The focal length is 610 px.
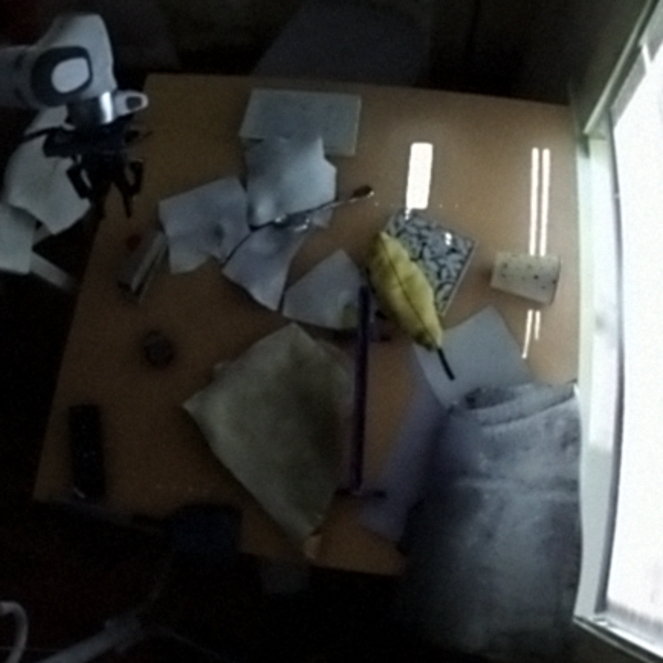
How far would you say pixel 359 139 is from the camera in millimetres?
1120

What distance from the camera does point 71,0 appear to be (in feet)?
5.04

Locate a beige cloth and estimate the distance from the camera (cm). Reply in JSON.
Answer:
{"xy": [254, 413], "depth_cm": 96.5}

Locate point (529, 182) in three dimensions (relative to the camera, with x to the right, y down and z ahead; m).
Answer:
(0.372, -0.270, 1.078)

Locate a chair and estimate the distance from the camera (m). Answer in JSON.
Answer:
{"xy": [396, 51], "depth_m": 1.476}

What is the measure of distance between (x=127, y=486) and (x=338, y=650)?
0.87 m

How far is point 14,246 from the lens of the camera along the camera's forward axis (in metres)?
0.97

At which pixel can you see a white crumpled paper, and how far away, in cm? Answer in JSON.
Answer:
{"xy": [269, 249], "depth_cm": 105.7}

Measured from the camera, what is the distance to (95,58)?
798mm

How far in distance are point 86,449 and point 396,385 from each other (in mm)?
529

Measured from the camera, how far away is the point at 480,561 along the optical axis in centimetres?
84.0

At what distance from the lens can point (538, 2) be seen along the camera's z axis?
1635 millimetres

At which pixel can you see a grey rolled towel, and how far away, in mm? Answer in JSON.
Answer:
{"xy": [527, 549], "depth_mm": 831}

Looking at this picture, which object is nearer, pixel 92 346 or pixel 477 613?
pixel 477 613

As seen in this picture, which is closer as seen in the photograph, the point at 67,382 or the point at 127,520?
the point at 127,520

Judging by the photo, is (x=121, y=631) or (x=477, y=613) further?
(x=121, y=631)

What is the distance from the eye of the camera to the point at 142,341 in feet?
3.41

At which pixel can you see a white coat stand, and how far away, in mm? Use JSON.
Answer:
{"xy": [119, 628], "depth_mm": 1126}

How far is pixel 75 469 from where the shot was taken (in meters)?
0.96

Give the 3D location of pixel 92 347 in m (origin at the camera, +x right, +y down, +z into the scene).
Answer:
(-0.427, 0.036, 1.042)

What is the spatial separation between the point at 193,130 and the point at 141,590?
1.28 metres

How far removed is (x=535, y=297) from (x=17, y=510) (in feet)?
5.31
